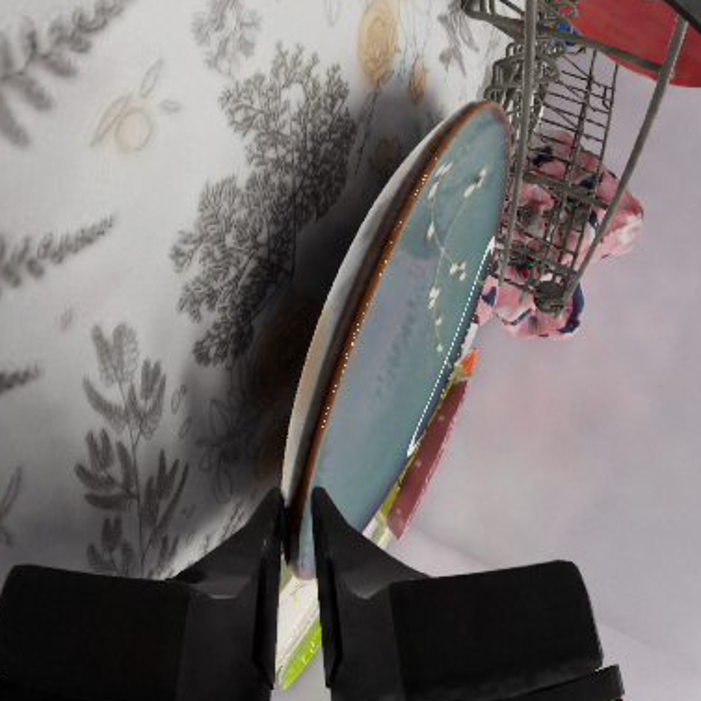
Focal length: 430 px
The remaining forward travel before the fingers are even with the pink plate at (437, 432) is 153 millimeters.
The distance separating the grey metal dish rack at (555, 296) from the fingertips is 327 millimeters.
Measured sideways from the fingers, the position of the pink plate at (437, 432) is 123 millimeters to the right.
